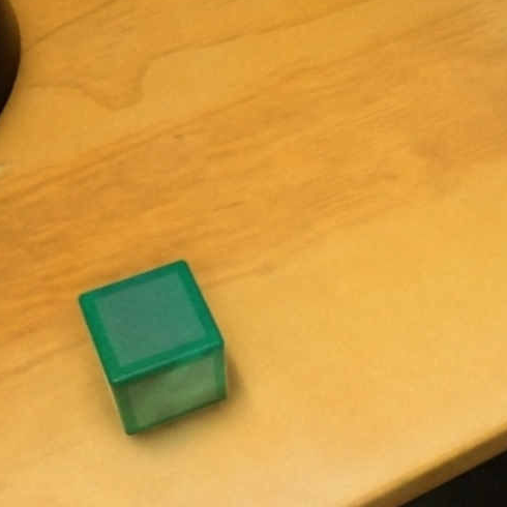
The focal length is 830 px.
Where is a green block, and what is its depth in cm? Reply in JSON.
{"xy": [137, 344], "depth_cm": 19.2}
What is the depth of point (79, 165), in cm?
26.3
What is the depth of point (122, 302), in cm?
19.9
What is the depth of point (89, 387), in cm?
22.1
